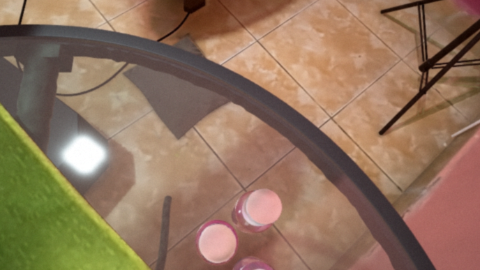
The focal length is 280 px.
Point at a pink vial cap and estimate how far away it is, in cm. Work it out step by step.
Pixel: (257, 212)
Opposite edges: (261, 188), (261, 226)
Apparent span = 226 − 188 = 38 px
Physical span ≈ 1.7 cm
Depth = focal length × physical span ÷ apparent span = 280 × 1.7 ÷ 38 = 12.5 cm
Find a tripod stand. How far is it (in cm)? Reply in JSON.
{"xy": [448, 48], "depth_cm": 91.9}
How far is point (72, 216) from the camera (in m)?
0.183
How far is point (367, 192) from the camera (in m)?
0.199
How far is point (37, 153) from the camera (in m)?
0.194
